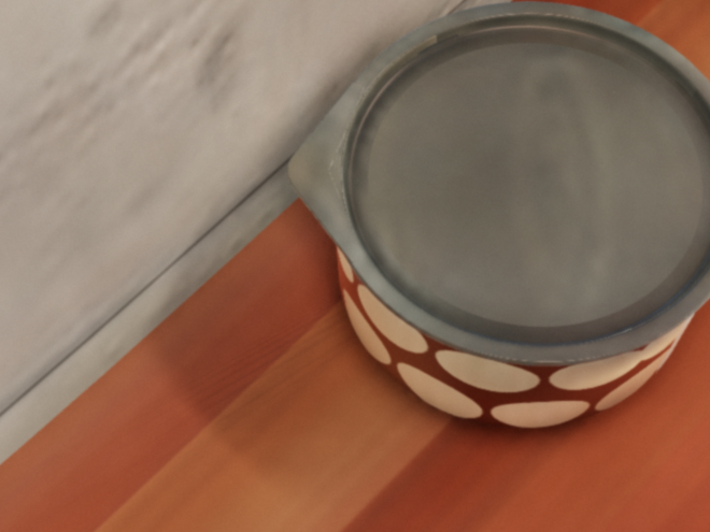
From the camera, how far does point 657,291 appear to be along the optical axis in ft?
0.67

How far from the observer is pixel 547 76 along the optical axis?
0.22 m

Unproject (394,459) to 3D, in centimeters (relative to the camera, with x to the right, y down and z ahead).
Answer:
(0.6, 3.1, 22.2)

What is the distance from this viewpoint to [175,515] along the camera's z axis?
8.56 inches

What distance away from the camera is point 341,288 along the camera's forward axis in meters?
0.23

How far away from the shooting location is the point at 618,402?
0.23m

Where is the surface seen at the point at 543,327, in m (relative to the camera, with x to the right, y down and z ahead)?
(0.027, 0.009, 0.201)

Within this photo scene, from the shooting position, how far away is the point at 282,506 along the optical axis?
21.8 centimetres

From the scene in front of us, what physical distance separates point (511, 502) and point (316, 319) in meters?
0.04

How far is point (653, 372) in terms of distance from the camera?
22.5cm

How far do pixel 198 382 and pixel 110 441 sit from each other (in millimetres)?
17

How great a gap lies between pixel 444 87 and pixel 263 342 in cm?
5.2

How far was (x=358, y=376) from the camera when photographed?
0.751 ft

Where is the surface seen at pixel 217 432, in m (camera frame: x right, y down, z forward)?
(-0.022, 0.027, 0.224)

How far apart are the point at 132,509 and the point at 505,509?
5.9 cm

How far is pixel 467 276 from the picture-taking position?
0.20 meters

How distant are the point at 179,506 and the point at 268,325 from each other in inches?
1.37
